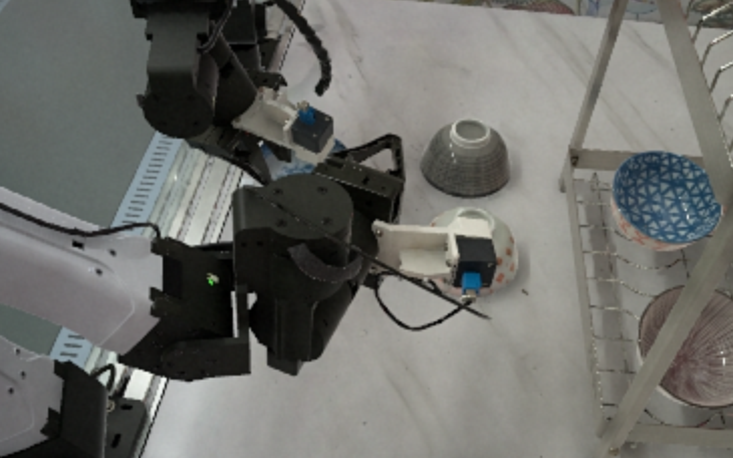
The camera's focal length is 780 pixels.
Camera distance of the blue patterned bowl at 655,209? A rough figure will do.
34 in
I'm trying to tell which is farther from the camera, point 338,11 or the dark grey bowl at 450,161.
point 338,11
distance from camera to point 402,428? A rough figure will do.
29 in
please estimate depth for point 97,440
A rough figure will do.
23 in
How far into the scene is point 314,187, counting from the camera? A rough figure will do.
19 in
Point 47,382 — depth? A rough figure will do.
22 in
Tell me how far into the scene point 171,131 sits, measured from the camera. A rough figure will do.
26 in
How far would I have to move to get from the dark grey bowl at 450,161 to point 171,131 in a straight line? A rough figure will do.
15 in
